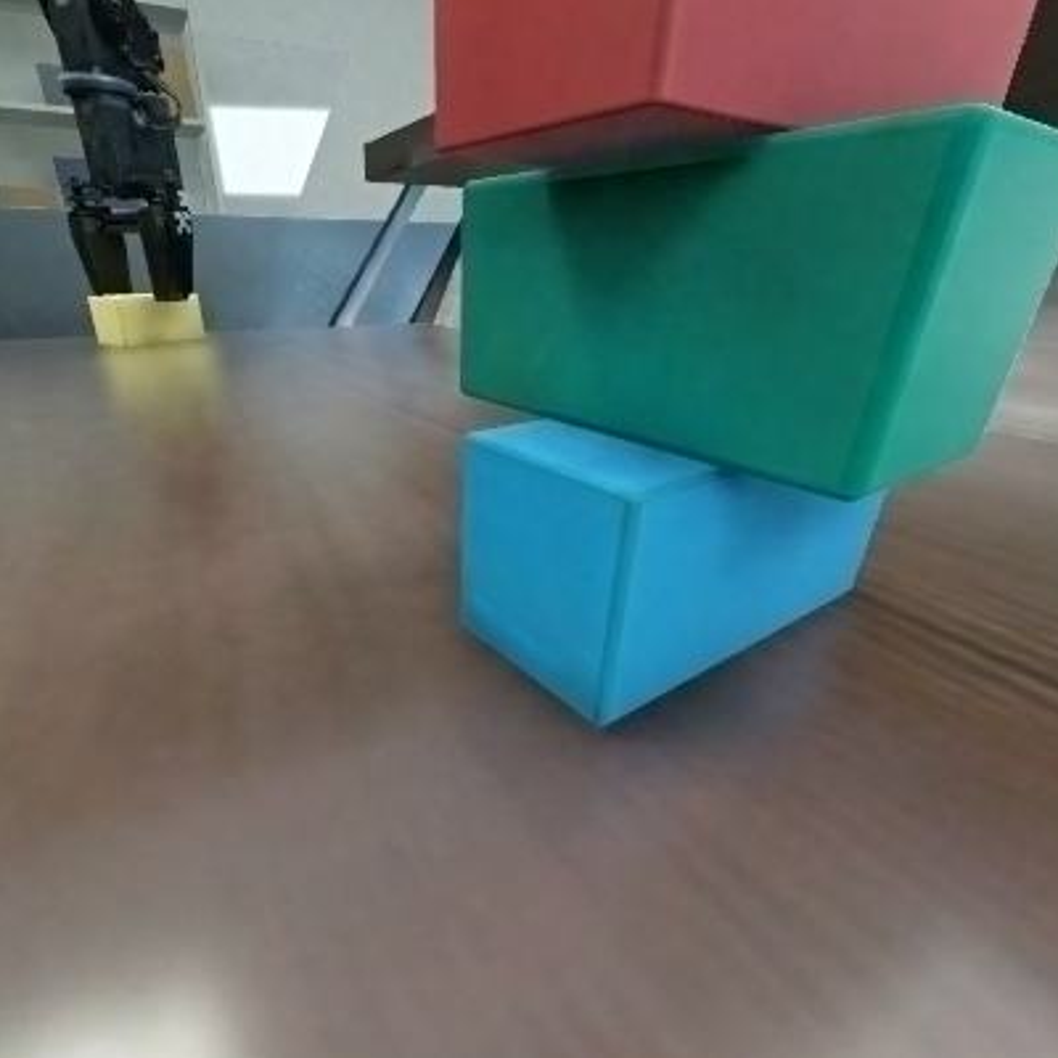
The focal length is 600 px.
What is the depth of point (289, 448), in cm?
17.5
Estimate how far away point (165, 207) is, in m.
0.346
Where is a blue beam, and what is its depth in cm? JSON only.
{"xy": [638, 551], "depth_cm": 5.9}
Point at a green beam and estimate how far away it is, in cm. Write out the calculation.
Pixel: (736, 313)
Edge pixels: (760, 135), (816, 494)
Size in the image = √((816 - 760)² + (494 - 135)²) = 363 px
Actual size ≈ 3.1 cm
Depth = focal length · actual size / size in the image = 600 · 3.1 / 363 = 5.1 cm
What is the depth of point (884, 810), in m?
0.060
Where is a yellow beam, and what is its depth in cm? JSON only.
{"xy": [120, 316], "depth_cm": 36.6}
